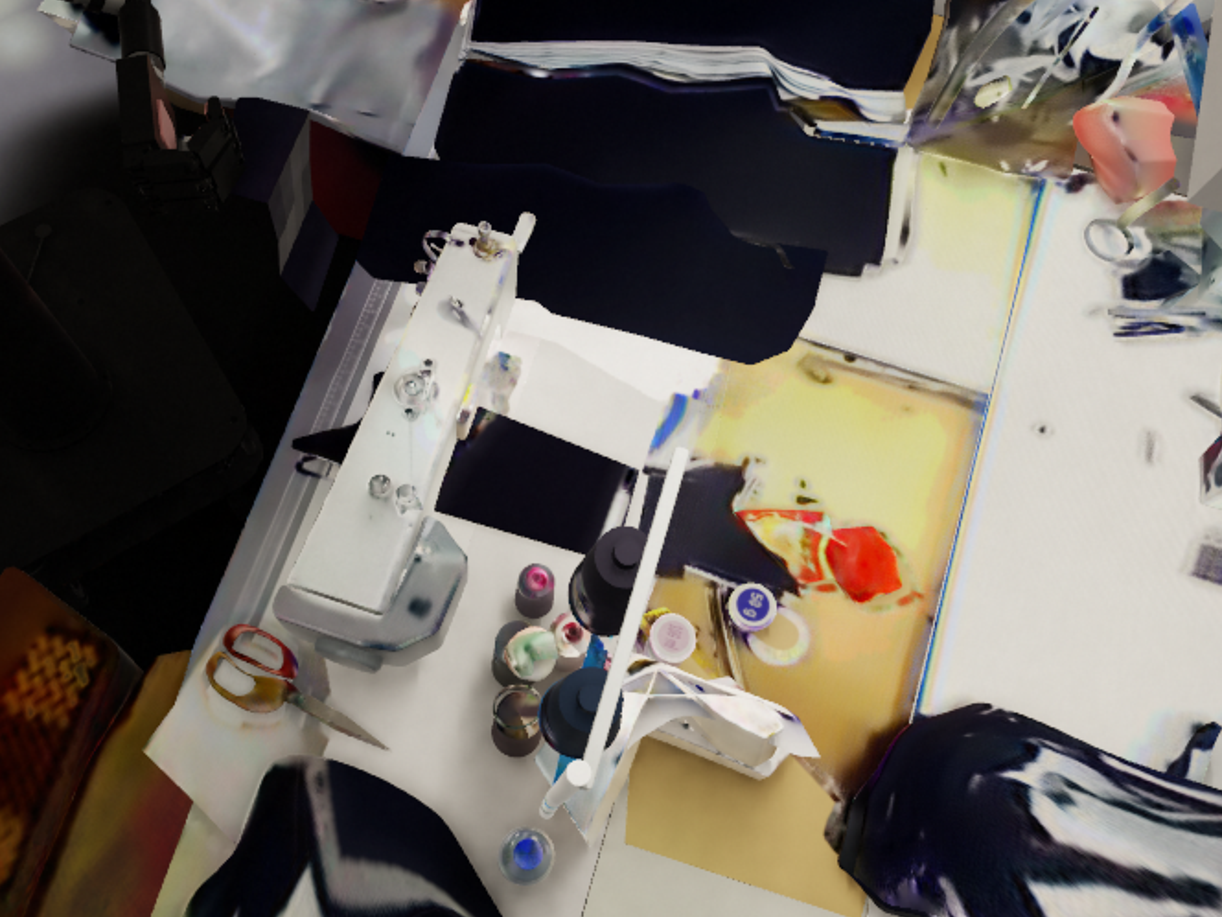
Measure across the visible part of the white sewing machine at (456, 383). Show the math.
Real span ≈ 59.0 cm
Edges: (349, 644), (527, 213)
Apparent span = √((527 - 349)² + (644 - 213)²) = 466 px
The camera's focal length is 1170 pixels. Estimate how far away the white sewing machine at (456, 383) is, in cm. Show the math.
Distance = focal length × real span / apparent span = 1170 × 59.0 / 466 = 148.1 cm
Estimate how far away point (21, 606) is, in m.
1.735
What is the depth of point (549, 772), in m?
1.276
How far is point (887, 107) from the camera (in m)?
1.808
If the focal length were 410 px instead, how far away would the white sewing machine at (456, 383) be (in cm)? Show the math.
Distance = focal length × real span / apparent span = 410 × 59.0 / 466 = 51.9 cm
